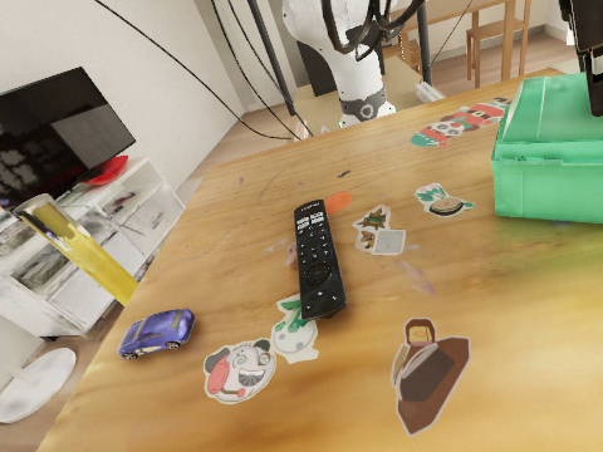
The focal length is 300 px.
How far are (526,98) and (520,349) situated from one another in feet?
0.564

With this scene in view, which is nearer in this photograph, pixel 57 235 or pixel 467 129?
pixel 467 129

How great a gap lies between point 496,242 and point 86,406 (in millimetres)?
361

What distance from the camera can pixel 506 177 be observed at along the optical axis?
0.230 m

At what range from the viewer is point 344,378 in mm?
202

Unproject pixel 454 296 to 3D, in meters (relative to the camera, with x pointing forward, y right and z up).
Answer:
(0.216, 0.114, -0.053)

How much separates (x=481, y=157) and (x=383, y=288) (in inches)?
8.24

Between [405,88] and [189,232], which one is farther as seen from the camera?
[405,88]

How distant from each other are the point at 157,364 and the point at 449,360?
0.233 metres

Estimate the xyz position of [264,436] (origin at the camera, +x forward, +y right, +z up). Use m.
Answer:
(0.194, -0.022, -0.132)

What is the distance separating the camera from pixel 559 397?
0.491ft

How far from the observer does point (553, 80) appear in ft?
0.677

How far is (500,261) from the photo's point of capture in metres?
0.223

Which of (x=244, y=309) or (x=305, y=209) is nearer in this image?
(x=244, y=309)

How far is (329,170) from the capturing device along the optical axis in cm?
43.0

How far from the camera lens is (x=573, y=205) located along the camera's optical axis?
0.217m

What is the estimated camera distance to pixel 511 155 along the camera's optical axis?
21.6 centimetres
